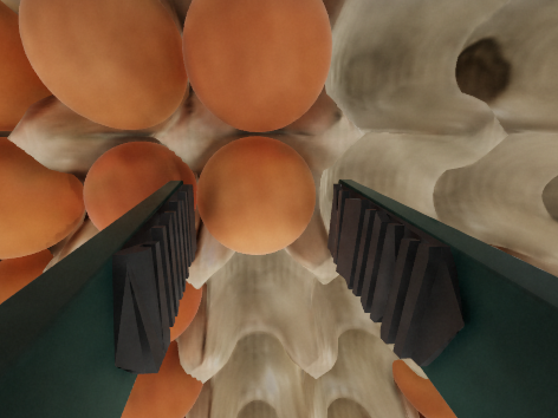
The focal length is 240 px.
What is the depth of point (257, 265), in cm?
14.0
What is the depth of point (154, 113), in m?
0.081
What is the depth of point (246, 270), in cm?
14.0
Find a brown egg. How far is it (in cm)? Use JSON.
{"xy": [276, 196], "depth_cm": 7.2}
